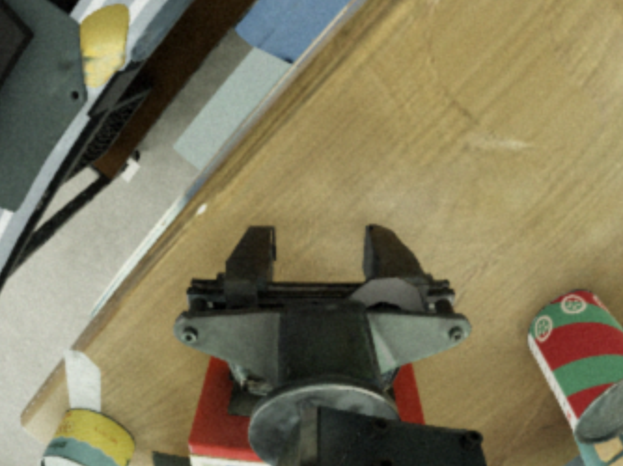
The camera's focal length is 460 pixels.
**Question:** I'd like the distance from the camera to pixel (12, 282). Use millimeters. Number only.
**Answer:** 1088

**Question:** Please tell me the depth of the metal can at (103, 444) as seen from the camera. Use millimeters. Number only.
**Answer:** 296

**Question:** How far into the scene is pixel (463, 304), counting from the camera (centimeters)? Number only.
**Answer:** 26.1

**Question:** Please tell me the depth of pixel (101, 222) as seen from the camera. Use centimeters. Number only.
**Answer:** 98.8

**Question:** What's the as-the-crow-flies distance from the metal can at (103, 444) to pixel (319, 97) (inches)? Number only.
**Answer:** 11.4

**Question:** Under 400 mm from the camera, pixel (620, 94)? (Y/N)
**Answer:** Y

